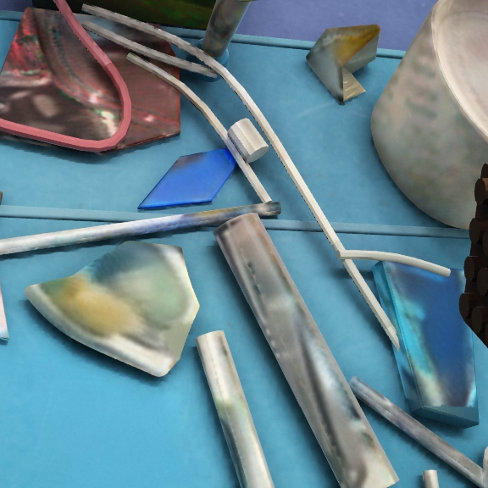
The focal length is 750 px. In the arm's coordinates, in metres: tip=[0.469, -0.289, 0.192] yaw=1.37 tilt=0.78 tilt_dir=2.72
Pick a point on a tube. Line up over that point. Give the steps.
Tube: at (337, 405)
Going straight down, the gripper lands at: (61, 421)
Gap right in the picture ≈ 0.090 m
Gap up in the picture ≈ 0.005 m
Picture right, in the arm's axes = (cos(yaw), sin(yaw)) = (cos(1.37), sin(1.37)) = (0.199, 0.980)
Picture up, in the arm's axes = (-sin(yaw), cos(yaw)) = (-0.980, 0.199)
Move = gap right * picture right + gap up * picture up = 0.090 * (0.199, 0.980) + 0.005 * (-0.980, 0.199) = (0.013, 0.089) m
New position = tip + move = (0.469, -0.289) + (0.013, 0.089) = (0.482, -0.200) m
Length of the move = sqrt(0.013^2 + 0.089^2) = 0.090 m
Lined up already (within 0.02 m)? 0.090 >= 0.02, so no
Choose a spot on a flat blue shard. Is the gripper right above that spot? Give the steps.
Flat blue shard: at (213, 173)
Going straight down, the gripper lands at: (61, 421)
Gap right in the picture ≈ 0.054 m
Gap up in the picture ≈ 0.097 m
Picture right, in the arm's axes = (cos(yaw), sin(yaw)) = (cos(1.37), sin(1.37)) = (0.199, 0.980)
Picture up, in the arm's axes = (-sin(yaw), cos(yaw)) = (-0.980, 0.199)
Move = gap right * picture right + gap up * picture up = 0.054 * (0.199, 0.980) + 0.097 * (-0.980, 0.199) = (-0.084, 0.072) m
New position = tip + move = (0.469, -0.289) + (-0.084, 0.072) = (0.385, -0.217) m
Length of the move = sqrt((-0.084)^2 + 0.072^2) = 0.111 m
Lined up (within 0.02 m)? 0.111 >= 0.02, so no
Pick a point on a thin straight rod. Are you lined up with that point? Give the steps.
Thin straight rod: at (120, 227)
Going straight down, the gripper lands at: (61, 421)
Gap right in the picture ≈ 0.018 m
Gap up in the picture ≈ 0.069 m
Picture right, in the arm's axes = (cos(yaw), sin(yaw)) = (cos(1.37), sin(1.37)) = (0.199, 0.980)
Picture up, in the arm's axes = (-sin(yaw), cos(yaw)) = (-0.980, 0.199)
Move = gap right * picture right + gap up * picture up = 0.018 * (0.199, 0.980) + 0.069 * (-0.980, 0.199) = (-0.064, 0.031) m
New position = tip + move = (0.469, -0.289) + (-0.064, 0.031) = (0.405, -0.258) m
Length of the move = sqrt((-0.064)^2 + 0.031^2) = 0.071 m
Lined up (within 0.02 m)? 0.071 >= 0.02, so no
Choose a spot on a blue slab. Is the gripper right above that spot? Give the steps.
Blue slab: at (425, 317)
Going straight down, the gripper lands at: (61, 421)
Gap right in the picture ≈ 0.131 m
Gap up in the picture ≈ 0.041 m
Picture right, in the arm's axes = (cos(yaw), sin(yaw)) = (cos(1.37), sin(1.37)) = (0.199, 0.980)
Picture up, in the arm's axes = (-sin(yaw), cos(yaw)) = (-0.980, 0.199)
Move = gap right * picture right + gap up * picture up = 0.131 * (0.199, 0.980) + 0.041 * (-0.980, 0.199) = (-0.014, 0.137) m
New position = tip + move = (0.469, -0.289) + (-0.014, 0.137) = (0.455, -0.152) m
Length of the move = sqrt((-0.014)^2 + 0.137^2) = 0.138 m
Lined up (within 0.02 m)? 0.138 >= 0.02, so no
